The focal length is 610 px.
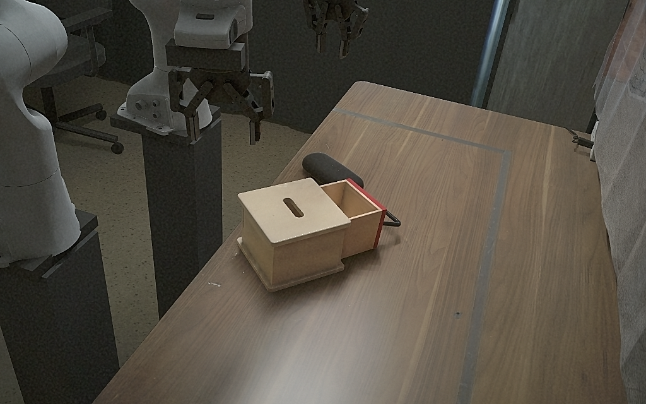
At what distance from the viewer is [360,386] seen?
894 mm

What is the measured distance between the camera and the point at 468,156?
58.21 inches

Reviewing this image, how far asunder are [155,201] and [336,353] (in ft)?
2.608

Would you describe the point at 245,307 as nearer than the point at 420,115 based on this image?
Yes

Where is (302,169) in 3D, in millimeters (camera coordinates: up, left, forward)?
(73, 46, 1364)

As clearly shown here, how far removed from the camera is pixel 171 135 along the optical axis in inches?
55.18

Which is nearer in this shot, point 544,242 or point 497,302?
point 497,302

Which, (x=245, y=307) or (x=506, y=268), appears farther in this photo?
(x=506, y=268)

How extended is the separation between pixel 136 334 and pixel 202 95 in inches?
56.90

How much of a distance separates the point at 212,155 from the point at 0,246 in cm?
60.2

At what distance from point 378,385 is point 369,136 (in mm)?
757

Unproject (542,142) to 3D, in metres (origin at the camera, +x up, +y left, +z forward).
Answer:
(0.152, -0.567, 1.568)

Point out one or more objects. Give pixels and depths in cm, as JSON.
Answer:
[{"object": "light wooden box", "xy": [315, 246], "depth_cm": 103.6}]

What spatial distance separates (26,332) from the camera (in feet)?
3.723

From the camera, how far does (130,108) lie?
1445 millimetres

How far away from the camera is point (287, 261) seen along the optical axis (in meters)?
1.021

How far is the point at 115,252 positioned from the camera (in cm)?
237.3

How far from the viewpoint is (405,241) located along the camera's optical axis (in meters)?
1.184
